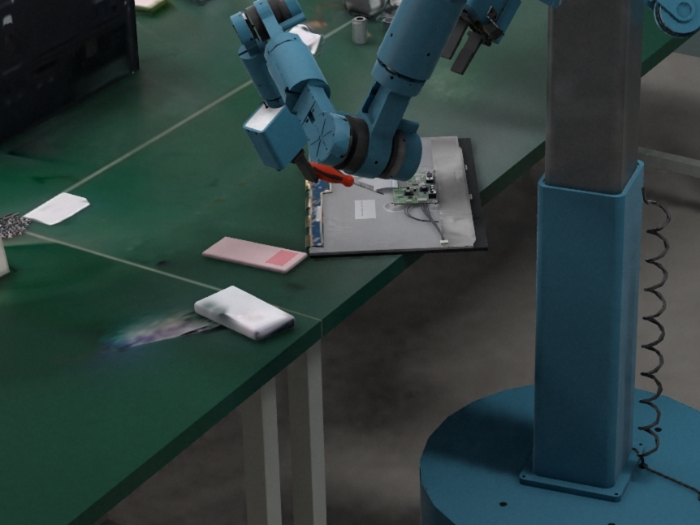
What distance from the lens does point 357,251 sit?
3619mm

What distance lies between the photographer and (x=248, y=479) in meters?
3.557

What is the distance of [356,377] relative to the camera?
15.500ft

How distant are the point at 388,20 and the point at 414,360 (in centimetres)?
76.0

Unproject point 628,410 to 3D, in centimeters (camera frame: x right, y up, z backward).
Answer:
(47.0, -25.0, -383.8)

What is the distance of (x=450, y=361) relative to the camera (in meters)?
4.773

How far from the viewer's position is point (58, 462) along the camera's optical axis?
10.234ft

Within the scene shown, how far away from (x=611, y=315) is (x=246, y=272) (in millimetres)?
590

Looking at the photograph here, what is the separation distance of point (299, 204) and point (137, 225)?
27.1cm

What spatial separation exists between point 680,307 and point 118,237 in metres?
1.665

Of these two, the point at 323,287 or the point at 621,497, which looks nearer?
the point at 323,287

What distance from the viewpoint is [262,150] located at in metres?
3.485

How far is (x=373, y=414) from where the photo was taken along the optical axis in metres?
4.598

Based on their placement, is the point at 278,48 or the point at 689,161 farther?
the point at 689,161

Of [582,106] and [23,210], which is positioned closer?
[582,106]

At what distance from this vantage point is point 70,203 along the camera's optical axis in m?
3.809

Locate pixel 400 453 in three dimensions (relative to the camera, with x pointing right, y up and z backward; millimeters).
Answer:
(99, -376, -4467)
